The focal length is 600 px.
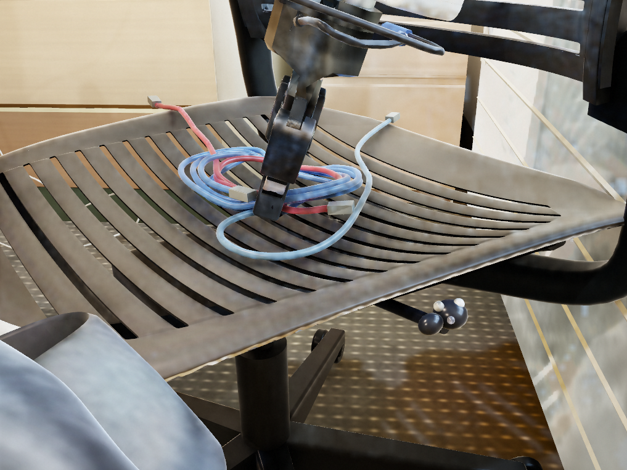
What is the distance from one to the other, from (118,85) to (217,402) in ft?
2.66

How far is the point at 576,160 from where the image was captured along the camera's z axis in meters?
0.61

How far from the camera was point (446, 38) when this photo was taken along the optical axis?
57.7 cm

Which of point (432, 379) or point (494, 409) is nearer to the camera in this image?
point (494, 409)

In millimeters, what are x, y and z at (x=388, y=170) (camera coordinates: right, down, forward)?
(79, -68, 634)

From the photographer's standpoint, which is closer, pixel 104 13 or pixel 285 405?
pixel 285 405

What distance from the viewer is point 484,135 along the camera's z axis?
1078mm

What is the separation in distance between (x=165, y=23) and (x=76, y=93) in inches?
10.79

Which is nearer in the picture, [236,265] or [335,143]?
[236,265]

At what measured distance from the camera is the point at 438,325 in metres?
0.33

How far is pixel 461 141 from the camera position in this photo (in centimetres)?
205.6

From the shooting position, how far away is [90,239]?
44.6cm

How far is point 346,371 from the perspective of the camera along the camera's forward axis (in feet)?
3.12

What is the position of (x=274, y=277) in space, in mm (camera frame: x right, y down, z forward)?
(-25, 28, 392)

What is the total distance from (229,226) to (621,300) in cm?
33.1

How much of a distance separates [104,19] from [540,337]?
1097 mm

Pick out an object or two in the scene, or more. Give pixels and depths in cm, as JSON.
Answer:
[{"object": "black office chair", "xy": [235, 299], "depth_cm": 35.0}]

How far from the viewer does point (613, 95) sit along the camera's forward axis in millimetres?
401
